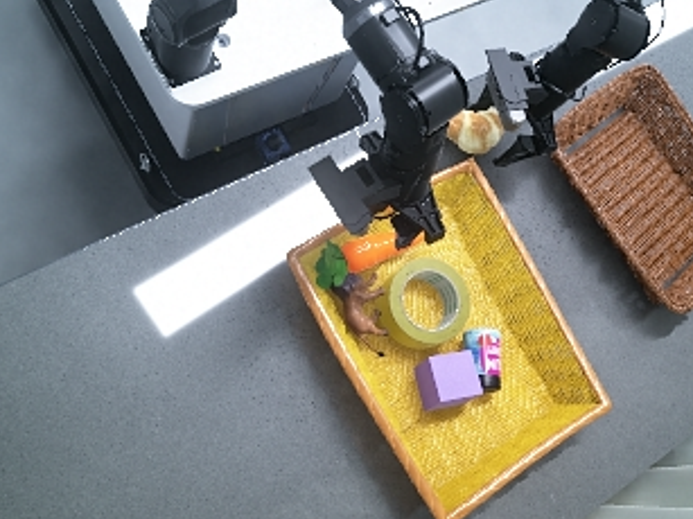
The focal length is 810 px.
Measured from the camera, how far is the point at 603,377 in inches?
43.58

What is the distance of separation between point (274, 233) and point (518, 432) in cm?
39.9

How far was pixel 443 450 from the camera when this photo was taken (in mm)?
999

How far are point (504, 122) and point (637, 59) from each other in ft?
1.425

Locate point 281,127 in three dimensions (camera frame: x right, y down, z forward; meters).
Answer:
(-0.147, -0.297, 1.829)

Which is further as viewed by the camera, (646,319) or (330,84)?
(330,84)

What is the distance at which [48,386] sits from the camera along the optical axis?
90.1cm

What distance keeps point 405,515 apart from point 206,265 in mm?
385

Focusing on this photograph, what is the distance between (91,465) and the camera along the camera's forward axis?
0.894m

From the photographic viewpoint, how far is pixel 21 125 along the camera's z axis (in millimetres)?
1817

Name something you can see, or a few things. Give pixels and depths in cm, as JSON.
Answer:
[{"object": "purple block", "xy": [432, 375], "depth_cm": 97.0}, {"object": "brown wicker basket", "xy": [617, 89], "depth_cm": 116.3}, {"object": "toy carrot", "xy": [364, 247], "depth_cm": 100.2}, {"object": "bottle", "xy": [484, 344], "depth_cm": 100.9}, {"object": "yellow tape", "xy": [398, 280], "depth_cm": 99.7}, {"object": "toy lion", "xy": [357, 326], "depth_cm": 98.4}]

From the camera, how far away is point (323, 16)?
1.229m

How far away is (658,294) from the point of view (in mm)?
1089

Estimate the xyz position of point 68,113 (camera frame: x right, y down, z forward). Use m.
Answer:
(-0.626, -0.329, 1.853)

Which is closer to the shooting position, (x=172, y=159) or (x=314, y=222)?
(x=314, y=222)

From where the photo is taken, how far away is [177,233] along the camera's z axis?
38.76 inches

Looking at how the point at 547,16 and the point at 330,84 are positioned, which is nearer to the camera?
the point at 330,84

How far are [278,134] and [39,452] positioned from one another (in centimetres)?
106.5
